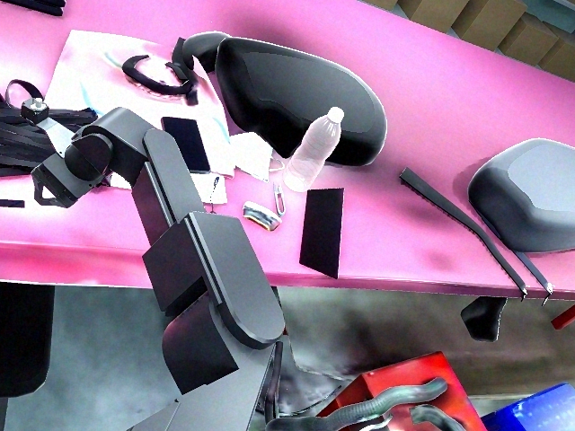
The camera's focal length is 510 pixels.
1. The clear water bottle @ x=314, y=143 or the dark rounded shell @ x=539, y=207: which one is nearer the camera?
The clear water bottle.
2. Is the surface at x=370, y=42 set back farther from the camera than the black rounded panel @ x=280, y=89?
Yes.
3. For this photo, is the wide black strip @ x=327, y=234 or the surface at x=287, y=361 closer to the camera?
The wide black strip @ x=327, y=234.
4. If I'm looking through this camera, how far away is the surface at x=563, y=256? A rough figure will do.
5 feet.
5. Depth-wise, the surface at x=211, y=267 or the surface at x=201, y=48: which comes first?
The surface at x=211, y=267.
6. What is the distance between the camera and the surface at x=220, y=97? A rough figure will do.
4 feet.
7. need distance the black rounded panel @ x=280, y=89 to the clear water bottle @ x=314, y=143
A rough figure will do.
1 foot.
